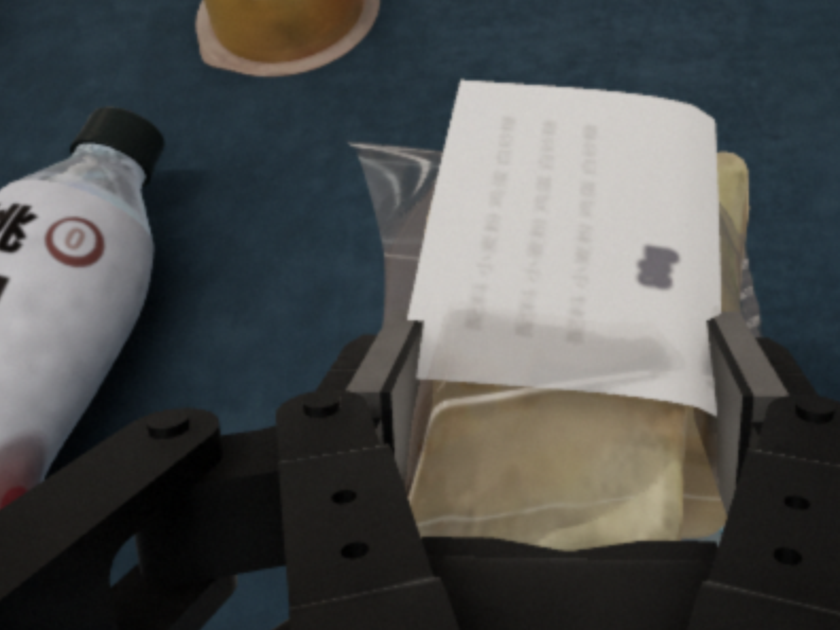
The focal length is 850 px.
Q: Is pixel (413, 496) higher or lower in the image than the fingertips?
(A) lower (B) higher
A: (A) lower
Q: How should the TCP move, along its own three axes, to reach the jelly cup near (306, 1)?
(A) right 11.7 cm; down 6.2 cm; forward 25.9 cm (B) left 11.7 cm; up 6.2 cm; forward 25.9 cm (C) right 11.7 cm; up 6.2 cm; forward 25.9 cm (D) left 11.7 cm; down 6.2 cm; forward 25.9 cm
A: (B) left 11.7 cm; up 6.2 cm; forward 25.9 cm
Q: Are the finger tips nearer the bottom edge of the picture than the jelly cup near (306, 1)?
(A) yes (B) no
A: (A) yes
